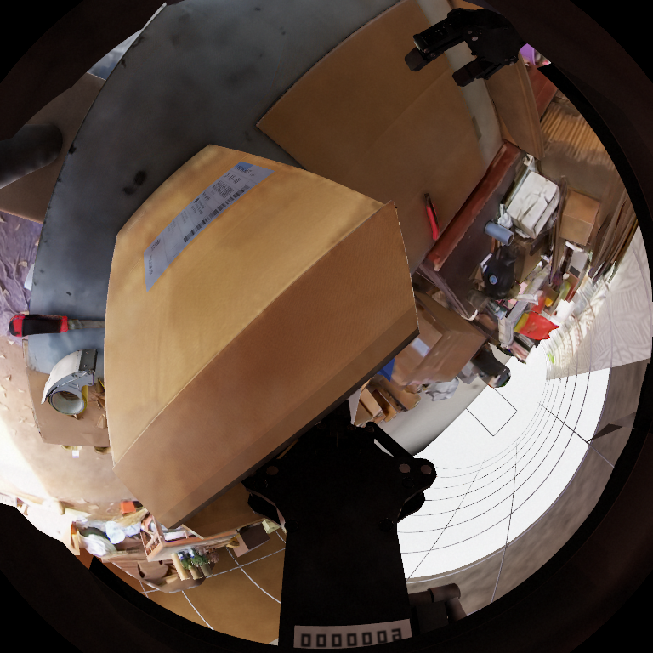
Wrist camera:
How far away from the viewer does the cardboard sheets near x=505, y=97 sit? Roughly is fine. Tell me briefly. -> Along the camera's viewing axis, the cardboard sheets near x=505, y=97 is 20 in out.
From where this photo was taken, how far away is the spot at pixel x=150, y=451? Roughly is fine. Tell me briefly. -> The spot at pixel x=150, y=451 lies at roughly 4 in from the camera.
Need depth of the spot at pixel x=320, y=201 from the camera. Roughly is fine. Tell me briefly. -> The spot at pixel x=320, y=201 appears at a camera distance of 5 in.
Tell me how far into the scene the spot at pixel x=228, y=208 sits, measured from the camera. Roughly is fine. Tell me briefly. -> Looking through the camera, the spot at pixel x=228, y=208 is about 7 in away.
